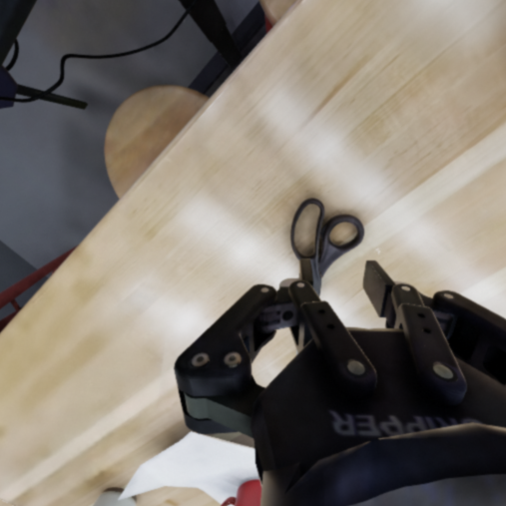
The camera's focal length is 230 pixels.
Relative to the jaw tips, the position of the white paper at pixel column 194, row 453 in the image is lower.
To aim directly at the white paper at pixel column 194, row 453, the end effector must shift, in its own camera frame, down.
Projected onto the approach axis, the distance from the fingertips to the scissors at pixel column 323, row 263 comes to 64 mm.
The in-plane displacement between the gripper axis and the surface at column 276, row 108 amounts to 46 mm left and 115 mm up.
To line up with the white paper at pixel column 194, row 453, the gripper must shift left.
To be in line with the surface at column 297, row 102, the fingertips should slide 29 mm left.
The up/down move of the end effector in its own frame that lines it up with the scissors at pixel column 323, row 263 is 25 mm down.
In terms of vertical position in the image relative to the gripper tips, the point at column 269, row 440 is further down.
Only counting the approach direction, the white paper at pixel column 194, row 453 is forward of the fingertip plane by 58 mm.
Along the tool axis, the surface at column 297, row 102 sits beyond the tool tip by 75 mm.
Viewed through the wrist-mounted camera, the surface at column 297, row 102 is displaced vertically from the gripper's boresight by 120 mm up.
